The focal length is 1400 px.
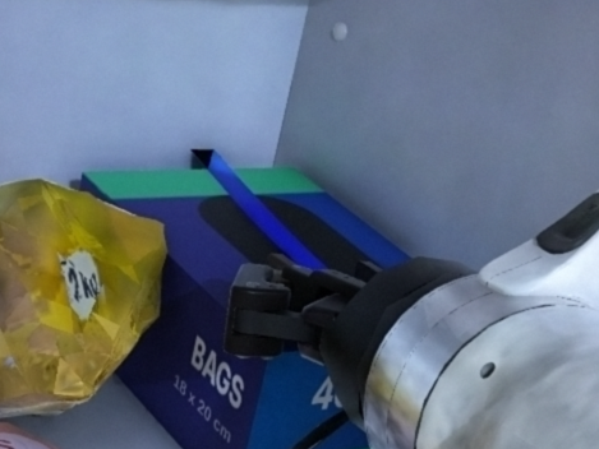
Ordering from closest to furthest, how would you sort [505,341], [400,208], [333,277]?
1. [505,341]
2. [333,277]
3. [400,208]

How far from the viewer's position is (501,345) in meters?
0.419

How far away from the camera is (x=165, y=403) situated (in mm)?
666

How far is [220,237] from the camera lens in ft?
2.264

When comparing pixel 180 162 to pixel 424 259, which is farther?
pixel 180 162

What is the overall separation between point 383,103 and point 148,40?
0.426 feet

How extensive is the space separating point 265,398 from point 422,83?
205 millimetres

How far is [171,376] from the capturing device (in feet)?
2.166

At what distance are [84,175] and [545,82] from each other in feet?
0.790

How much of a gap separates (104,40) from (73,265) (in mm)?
170

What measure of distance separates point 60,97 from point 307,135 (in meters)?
0.149

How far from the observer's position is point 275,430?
2.012 feet

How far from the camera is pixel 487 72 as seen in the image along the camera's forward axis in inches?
26.85

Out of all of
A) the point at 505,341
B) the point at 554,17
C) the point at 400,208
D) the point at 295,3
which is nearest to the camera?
the point at 505,341

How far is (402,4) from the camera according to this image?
2.395 feet

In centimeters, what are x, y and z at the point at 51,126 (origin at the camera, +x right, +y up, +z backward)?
(-13.1, 5.2, -73.5)

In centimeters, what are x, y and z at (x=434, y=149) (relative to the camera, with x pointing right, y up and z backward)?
(6.9, 3.8, -71.5)

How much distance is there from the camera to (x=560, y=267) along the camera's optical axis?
44.9 centimetres

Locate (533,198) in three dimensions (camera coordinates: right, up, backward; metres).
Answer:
(0.110, 0.012, -0.661)

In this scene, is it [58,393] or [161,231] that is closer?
[58,393]

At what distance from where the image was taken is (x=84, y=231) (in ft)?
2.041

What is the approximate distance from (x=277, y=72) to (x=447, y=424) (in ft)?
1.374
